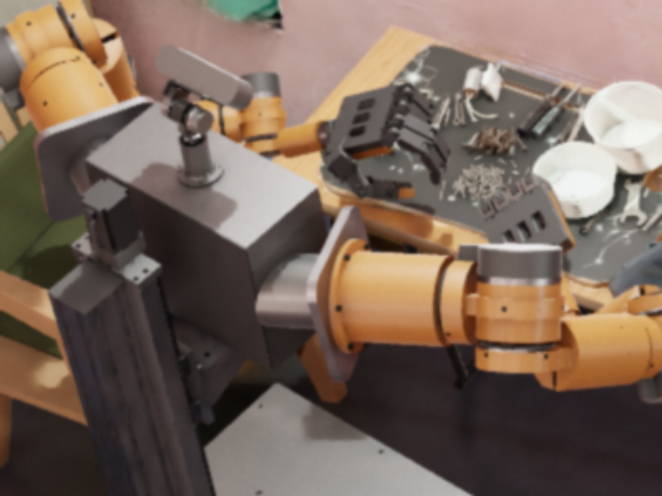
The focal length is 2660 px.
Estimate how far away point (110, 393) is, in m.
3.935
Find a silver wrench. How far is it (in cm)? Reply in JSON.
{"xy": [634, 191], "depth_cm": 459.9}
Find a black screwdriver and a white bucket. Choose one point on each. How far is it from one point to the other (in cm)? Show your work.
Black screwdriver: pixel (531, 116), depth ≈ 473.5 cm
White bucket: pixel (627, 128), depth ≈ 470.8 cm
Offset in the image plane ≈ 17.2 cm
Depth offset = 473.5 − 470.8 = 2.7 cm
Total distance = √(offset in the image plane² + depth offset²) = √(17.2² + 2.7²) = 17.4 cm
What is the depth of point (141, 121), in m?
4.046
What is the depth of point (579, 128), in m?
4.728
